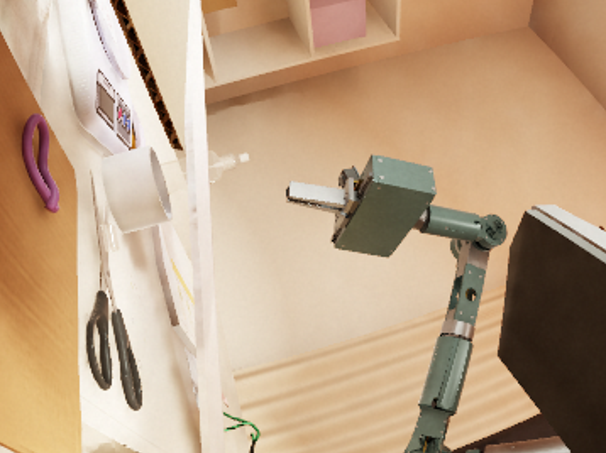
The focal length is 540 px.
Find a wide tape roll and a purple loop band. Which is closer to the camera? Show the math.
Wide tape roll: at (137, 185), depth ≈ 48.9 cm
Purple loop band: at (44, 191), depth ≈ 28.5 cm
Depths: 28.5 < 48.9
Closer to the camera: purple loop band
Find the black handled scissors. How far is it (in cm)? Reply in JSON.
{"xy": [102, 300], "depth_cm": 36.2}
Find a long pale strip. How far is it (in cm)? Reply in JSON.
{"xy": [205, 364], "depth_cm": 51.6}
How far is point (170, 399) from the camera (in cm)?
50.1
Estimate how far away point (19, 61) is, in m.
0.322
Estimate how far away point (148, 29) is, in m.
0.106
